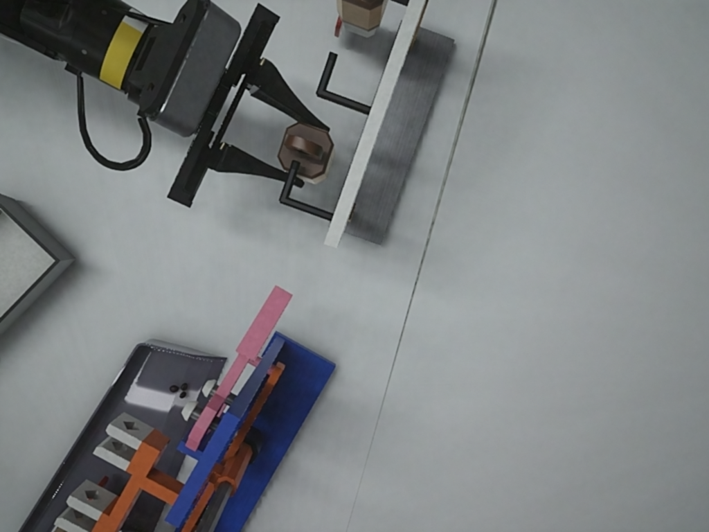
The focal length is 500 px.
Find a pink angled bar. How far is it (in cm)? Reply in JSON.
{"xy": [217, 405], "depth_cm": 31.8}
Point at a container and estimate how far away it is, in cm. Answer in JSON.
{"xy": [309, 141], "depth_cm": 36.4}
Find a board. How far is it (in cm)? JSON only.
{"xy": [388, 140], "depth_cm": 51.3}
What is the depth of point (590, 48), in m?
0.516
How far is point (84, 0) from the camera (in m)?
0.323
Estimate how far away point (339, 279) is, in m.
0.532
